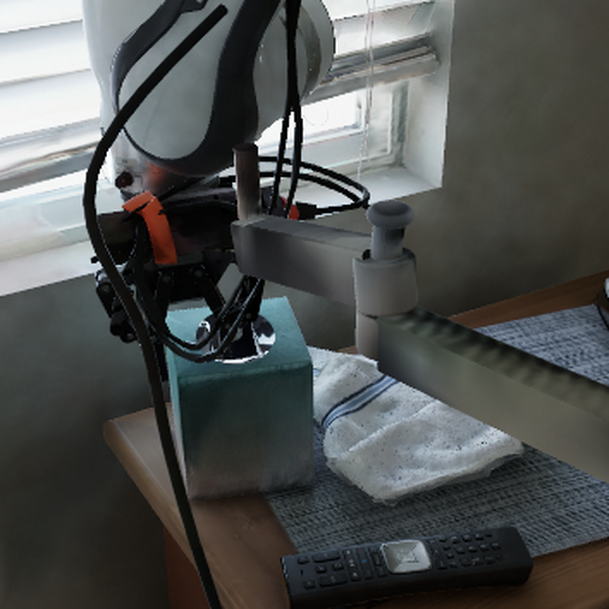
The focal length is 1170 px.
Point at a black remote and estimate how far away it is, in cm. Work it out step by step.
Pixel: (346, 585)
Edges: (282, 586), (526, 547)
Span in the image = sqrt((526 - 282)**2 + (586 - 547)**2) = 247 px
Real span ~ 19.0 cm
Depth = focal length * real span / span in the image = 1170 * 19.0 / 247 = 90.0 cm
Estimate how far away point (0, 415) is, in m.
1.162
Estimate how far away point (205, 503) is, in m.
1.001
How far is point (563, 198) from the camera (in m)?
1.356
